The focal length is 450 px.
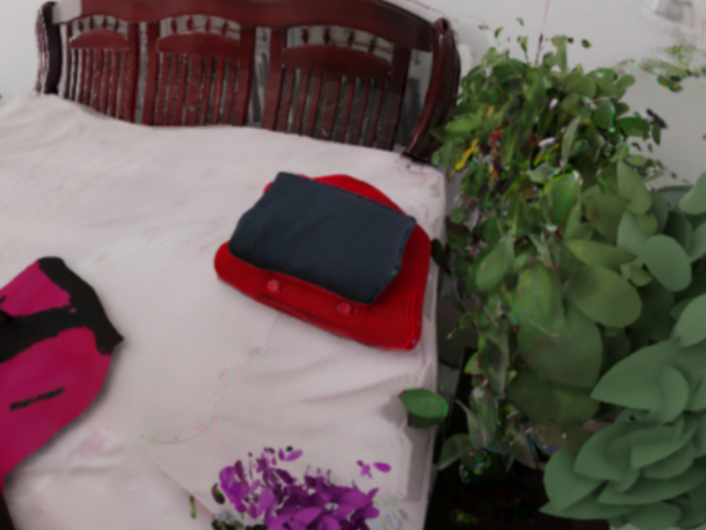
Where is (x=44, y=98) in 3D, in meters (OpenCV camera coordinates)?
(-1.295, -0.688, 1.506)

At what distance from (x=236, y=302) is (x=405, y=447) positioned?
0.40 m

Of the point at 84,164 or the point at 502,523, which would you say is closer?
the point at 502,523

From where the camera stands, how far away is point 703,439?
306mm

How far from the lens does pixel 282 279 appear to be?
2.562 feet

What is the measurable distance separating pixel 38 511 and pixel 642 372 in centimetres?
83.2

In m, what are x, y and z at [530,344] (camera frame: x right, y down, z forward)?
(0.188, 0.085, 0.452)

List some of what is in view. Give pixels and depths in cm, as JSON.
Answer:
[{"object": "bushy green plant", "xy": [603, 388], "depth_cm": 36.6}, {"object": "folded dark grey garment", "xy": [287, 227], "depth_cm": 76.8}]

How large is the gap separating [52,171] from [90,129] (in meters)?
0.28

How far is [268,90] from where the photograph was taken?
52.77 inches

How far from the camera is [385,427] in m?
0.69

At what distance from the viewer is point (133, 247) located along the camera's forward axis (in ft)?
3.15

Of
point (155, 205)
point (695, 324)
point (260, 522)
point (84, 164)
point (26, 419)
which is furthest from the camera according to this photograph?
point (84, 164)

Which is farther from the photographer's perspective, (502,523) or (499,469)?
(499,469)

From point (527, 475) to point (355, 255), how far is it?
1.538 ft

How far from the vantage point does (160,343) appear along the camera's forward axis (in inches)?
30.32

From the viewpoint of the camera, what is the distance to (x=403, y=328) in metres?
0.73

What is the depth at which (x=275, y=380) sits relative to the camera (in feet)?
2.40
